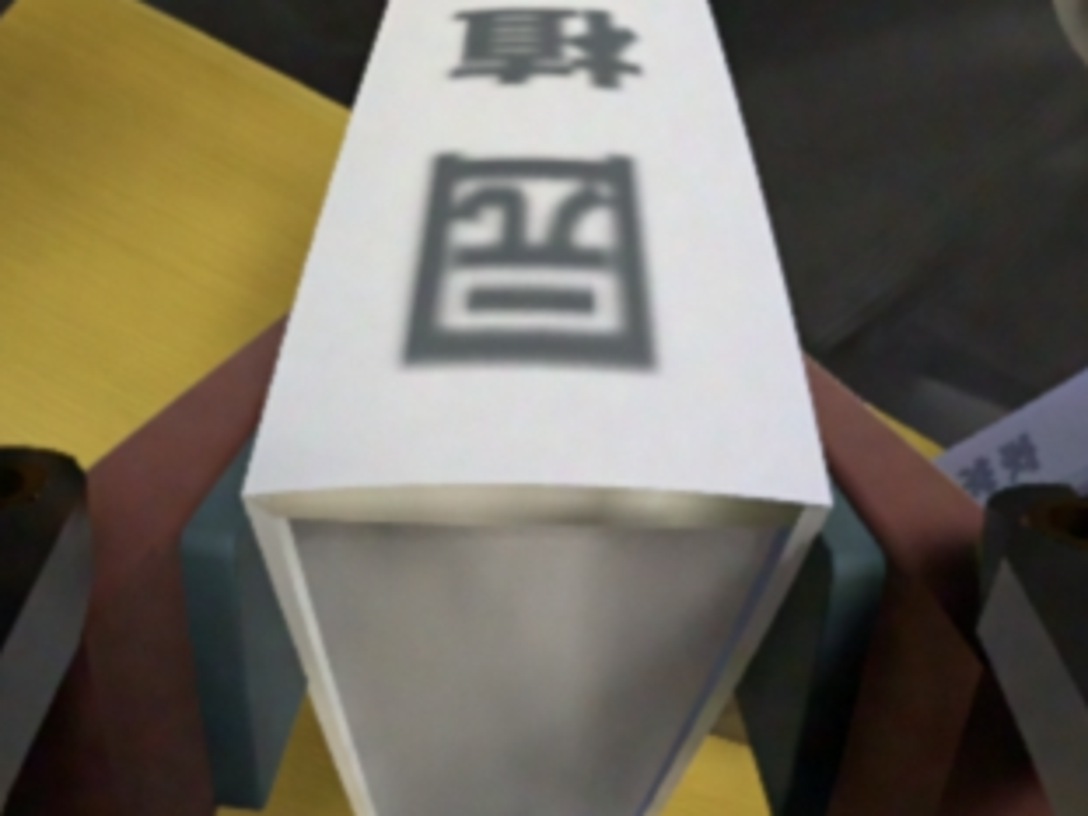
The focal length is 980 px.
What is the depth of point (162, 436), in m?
0.060
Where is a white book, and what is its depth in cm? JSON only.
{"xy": [596, 583], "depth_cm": 6.0}
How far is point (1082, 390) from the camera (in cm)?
34.2
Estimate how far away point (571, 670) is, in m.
0.069
